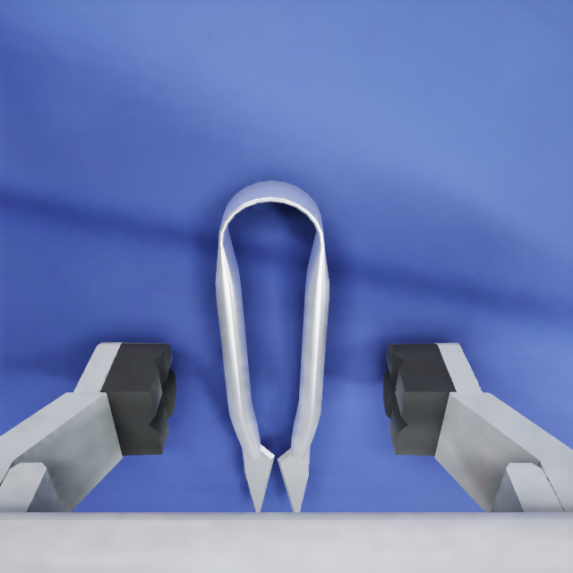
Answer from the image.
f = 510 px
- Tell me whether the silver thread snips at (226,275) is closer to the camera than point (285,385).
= yes
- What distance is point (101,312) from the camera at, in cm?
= 10.9
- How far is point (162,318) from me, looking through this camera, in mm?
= 110
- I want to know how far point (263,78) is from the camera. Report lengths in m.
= 0.084
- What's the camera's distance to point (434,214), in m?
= 0.097
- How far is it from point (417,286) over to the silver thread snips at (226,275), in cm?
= 4.0
